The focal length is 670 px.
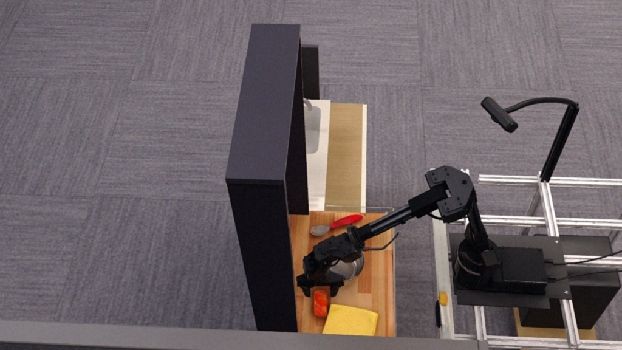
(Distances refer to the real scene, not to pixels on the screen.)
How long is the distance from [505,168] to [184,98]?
1.28 meters

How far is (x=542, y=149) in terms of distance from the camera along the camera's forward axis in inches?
98.40

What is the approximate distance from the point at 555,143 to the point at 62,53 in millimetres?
2162

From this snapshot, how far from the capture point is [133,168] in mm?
2493

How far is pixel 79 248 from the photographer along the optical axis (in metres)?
2.28

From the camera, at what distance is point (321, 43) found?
289.1 cm

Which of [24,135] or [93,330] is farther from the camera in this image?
[24,135]

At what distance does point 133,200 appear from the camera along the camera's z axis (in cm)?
240.4

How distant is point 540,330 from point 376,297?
2.435 ft

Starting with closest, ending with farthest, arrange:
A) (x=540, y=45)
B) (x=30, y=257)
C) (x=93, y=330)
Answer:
(x=93, y=330) → (x=30, y=257) → (x=540, y=45)

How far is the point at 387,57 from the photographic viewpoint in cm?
282.7

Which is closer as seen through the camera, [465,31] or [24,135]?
[24,135]

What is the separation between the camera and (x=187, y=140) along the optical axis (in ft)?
8.44

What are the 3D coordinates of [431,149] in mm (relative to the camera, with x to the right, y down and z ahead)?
(451, -94, 2511)

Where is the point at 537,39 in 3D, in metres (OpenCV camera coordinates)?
(0.971, -0.581, 2.872)

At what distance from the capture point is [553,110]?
261.8 cm

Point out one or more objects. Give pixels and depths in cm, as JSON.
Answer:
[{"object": "orange salmon", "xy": [318, 295], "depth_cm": 146.0}, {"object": "spoon", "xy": [319, 230], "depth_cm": 158.9}]

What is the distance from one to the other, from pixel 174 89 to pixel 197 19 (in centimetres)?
44.2
